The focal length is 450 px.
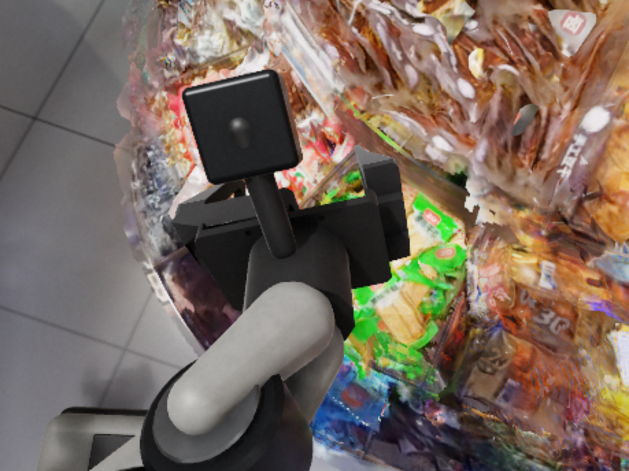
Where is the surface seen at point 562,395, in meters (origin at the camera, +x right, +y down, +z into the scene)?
(0.257, 0.166, 0.437)

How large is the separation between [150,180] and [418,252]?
55.6 centimetres

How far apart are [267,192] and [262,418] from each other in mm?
96

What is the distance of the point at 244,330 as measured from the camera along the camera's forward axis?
0.601 feet

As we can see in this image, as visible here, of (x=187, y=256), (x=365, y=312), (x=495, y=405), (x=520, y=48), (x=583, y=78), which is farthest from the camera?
(x=187, y=256)

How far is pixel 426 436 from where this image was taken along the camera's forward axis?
2.311 feet

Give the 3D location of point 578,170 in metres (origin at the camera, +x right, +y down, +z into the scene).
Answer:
(0.187, -0.046, 0.301)

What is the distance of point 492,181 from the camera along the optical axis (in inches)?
12.50

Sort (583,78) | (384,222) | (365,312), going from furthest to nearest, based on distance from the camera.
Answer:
(365,312) > (583,78) > (384,222)

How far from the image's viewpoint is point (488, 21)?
1.047 ft

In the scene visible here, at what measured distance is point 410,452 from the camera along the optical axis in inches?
28.35

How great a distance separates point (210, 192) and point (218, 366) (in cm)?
14.2

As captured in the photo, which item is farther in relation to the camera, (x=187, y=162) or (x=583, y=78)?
(x=187, y=162)

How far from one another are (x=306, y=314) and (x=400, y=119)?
18.6 centimetres

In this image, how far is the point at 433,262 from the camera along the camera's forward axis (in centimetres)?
52.7

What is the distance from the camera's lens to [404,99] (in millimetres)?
347

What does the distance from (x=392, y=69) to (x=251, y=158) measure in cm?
18.9

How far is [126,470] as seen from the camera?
0.548 ft

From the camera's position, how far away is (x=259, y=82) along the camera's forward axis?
187mm

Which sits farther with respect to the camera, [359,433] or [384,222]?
[359,433]

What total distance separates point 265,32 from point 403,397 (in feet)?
1.83

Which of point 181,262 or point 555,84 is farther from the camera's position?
point 181,262

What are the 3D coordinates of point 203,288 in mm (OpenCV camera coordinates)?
(-188, 92, 787)
